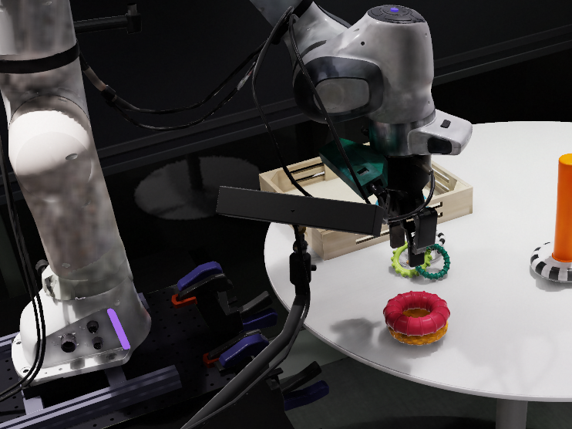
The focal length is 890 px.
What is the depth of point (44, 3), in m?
1.064
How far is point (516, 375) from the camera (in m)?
1.219
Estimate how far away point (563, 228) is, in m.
1.364
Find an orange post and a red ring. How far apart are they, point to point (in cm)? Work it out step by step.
Orange post: at (571, 258), depth ~ 138.9 cm
Red ring: at (407, 303), depth ~ 131.9 cm
Offset across the image ~ 27.8 cm
Depth offset = 138.9 - 131.9 = 7.0 cm
Straight-line distance = sqrt(offset across the image**2 + depth offset**2) = sqrt(27.8**2 + 7.0**2) = 28.7 cm
